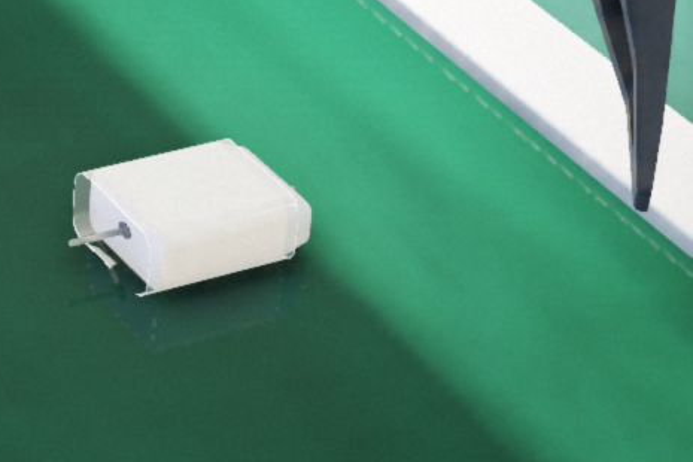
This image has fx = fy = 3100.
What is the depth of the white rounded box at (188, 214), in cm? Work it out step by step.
Real span ≈ 6.5 cm
Edges: (70, 244), (294, 188)
Span in pixels = √((294 − 70)² + (244 − 188)²) = 231 px
Depth = focal length × real span / span in pixels = 3100 × 6.5 / 231 = 87.2 cm
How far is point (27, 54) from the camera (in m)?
0.935
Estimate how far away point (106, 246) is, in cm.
84.5
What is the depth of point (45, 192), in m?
0.867
